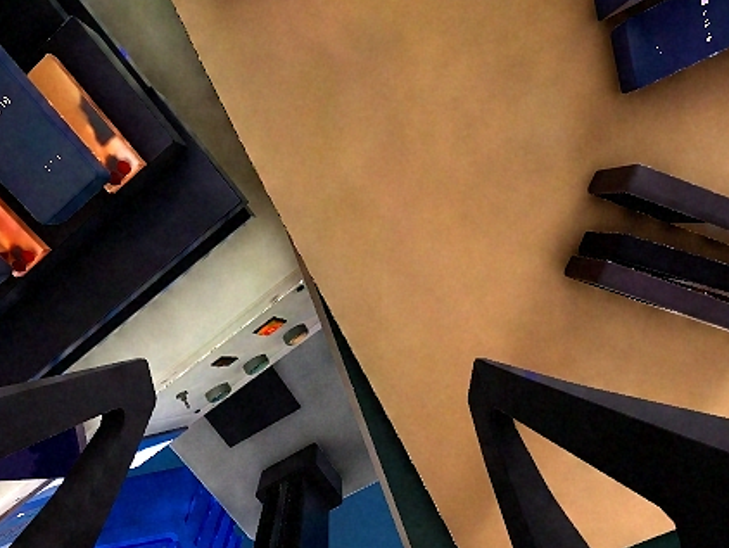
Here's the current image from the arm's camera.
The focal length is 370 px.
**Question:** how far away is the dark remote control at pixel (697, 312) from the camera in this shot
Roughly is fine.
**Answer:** 23 centimetres.

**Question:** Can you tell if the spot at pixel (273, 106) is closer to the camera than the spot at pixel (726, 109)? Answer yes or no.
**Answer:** Yes.

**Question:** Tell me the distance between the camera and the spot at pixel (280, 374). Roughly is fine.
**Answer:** 78 centimetres.

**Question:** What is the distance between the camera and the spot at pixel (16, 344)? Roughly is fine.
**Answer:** 21 centimetres.

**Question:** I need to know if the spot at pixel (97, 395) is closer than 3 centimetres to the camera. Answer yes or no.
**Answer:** No.

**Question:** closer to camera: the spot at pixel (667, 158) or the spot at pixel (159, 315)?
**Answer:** The spot at pixel (667, 158).

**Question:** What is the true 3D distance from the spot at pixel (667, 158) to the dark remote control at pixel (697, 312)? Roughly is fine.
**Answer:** 9 centimetres.

